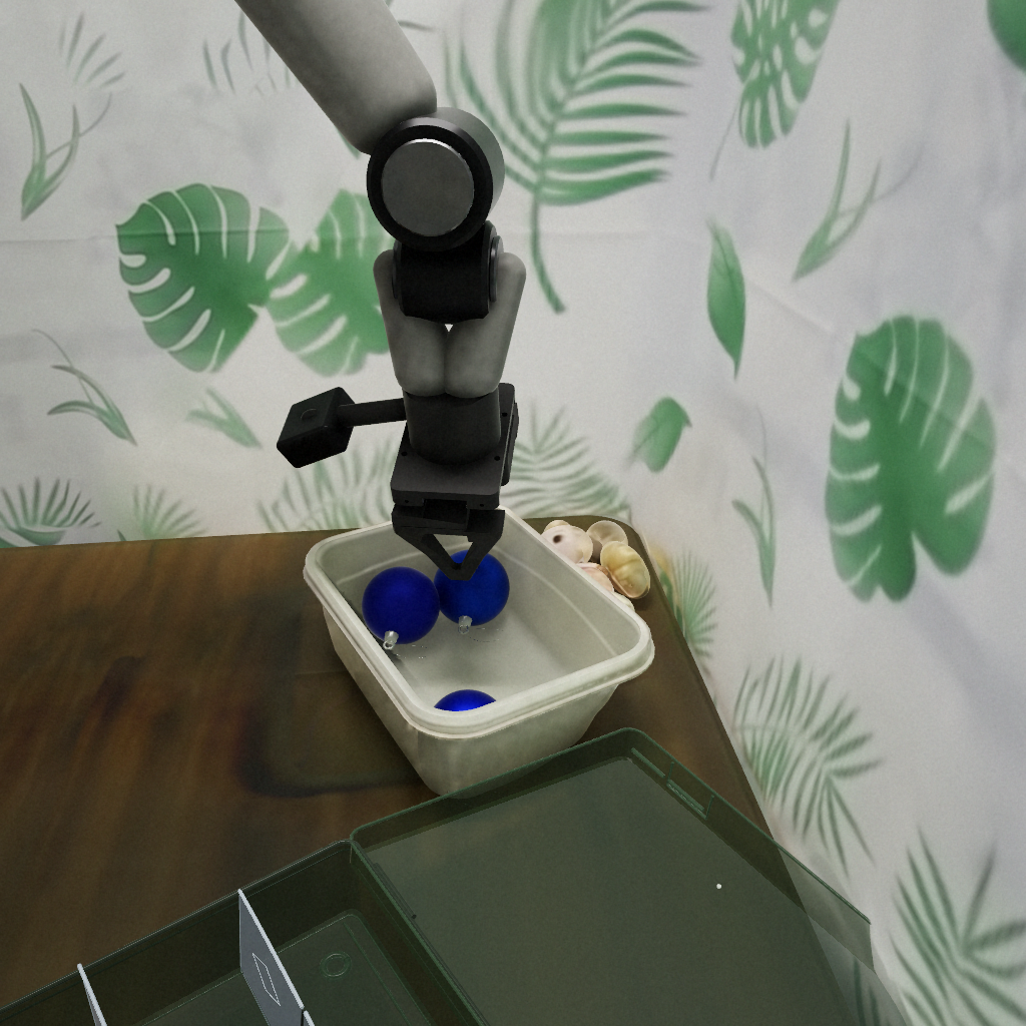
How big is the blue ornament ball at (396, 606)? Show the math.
True span ≈ 5.4 cm
Edges: (365, 623), (435, 587)
Apparent span = √((435 - 365)² + (623 - 587)²) = 79 px
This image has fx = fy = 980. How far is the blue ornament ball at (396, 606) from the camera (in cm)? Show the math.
Depth = focal length · true span / apparent span = 980 · 5.4 / 79 = 67.0 cm
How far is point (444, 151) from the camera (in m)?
0.470
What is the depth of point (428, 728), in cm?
53.1
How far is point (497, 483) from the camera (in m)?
0.575
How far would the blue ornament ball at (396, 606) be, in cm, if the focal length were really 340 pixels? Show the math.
Depth = focal length · true span / apparent span = 340 · 5.4 / 79 = 23.2 cm
